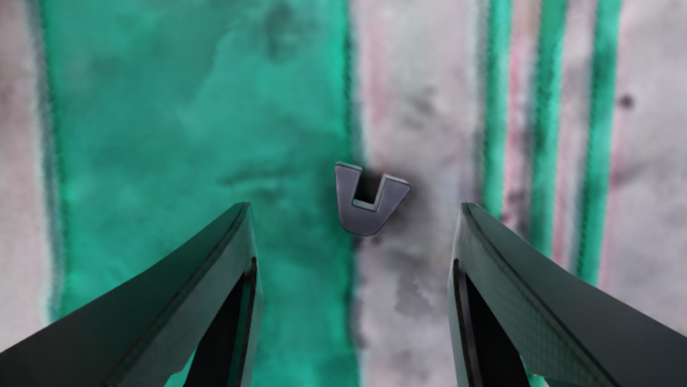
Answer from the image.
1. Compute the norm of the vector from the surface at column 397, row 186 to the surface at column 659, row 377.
0.068 m
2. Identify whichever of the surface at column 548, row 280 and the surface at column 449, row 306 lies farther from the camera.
The surface at column 449, row 306
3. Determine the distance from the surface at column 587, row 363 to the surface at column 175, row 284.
0.051 m
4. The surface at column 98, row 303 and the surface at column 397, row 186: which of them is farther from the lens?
The surface at column 397, row 186
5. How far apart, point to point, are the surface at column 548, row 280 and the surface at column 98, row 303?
0.060 m
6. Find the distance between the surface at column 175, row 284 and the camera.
0.068 m
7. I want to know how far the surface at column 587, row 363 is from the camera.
0.050 m
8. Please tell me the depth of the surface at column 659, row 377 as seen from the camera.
0.048 m
